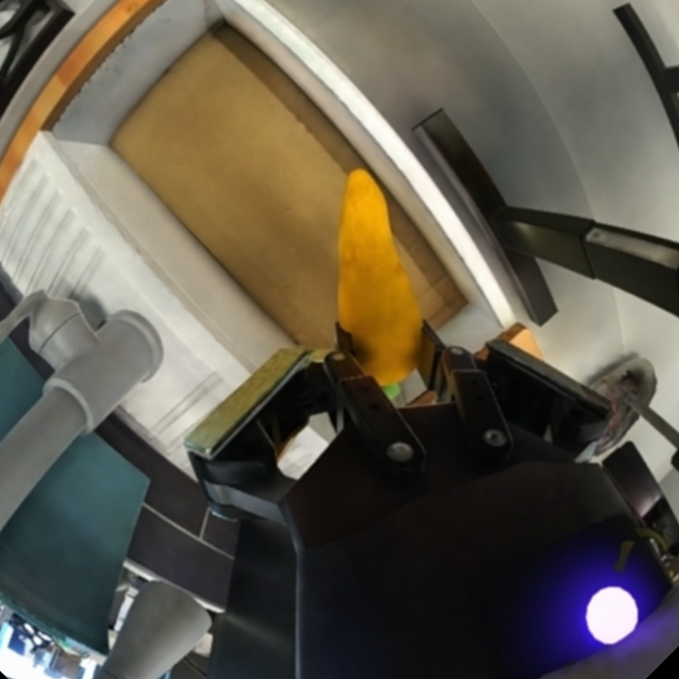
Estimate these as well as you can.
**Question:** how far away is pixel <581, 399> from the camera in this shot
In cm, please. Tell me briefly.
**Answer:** Pixel <581, 399> is at a depth of 9.0 centimeters.

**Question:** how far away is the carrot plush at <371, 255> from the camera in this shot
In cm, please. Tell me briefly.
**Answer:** The carrot plush at <371, 255> is at a depth of 14.4 centimeters.

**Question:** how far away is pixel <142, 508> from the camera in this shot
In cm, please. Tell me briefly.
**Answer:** Pixel <142, 508> is at a depth of 18.1 centimeters.

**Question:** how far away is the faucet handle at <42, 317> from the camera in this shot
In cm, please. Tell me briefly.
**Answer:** The faucet handle at <42, 317> is at a depth of 11.9 centimeters.

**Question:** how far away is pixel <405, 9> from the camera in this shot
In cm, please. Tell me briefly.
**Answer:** Pixel <405, 9> is at a depth of 48.5 centimeters.

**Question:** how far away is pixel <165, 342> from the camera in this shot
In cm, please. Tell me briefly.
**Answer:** Pixel <165, 342> is at a depth of 19.0 centimeters.

